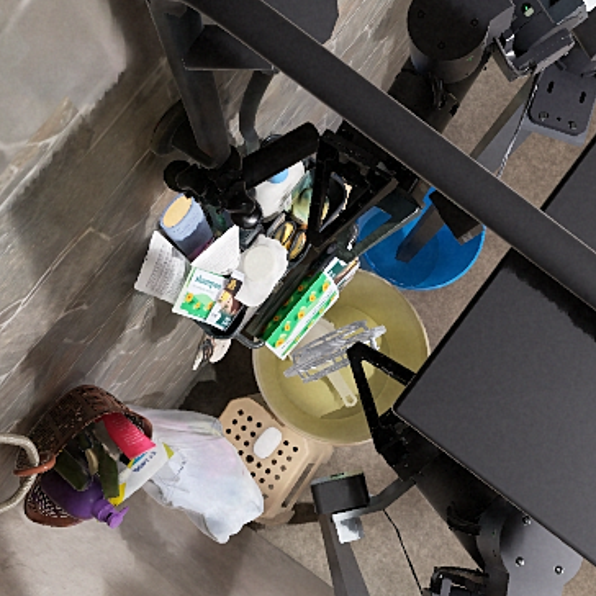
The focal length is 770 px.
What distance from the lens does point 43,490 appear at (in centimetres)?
106.3

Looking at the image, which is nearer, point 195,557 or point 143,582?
point 143,582

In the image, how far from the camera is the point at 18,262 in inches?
25.70

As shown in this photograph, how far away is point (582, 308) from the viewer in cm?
41.4

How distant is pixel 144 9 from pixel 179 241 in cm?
44.8

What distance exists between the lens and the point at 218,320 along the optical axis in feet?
3.525

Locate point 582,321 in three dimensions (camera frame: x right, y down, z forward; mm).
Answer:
(155, 13, 413)

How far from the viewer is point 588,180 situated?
1.387 feet

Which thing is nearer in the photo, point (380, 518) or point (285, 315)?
point (285, 315)

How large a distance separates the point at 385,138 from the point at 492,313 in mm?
112

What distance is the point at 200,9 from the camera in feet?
1.301

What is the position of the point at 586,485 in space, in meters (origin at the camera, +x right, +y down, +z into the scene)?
(0.155, 0.101, 0.403)

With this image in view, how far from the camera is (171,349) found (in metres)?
1.600

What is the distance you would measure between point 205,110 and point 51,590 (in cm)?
72.5

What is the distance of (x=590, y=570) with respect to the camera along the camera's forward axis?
223.6 cm

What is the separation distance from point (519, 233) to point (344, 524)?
1.052ft

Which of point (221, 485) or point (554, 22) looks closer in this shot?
point (554, 22)
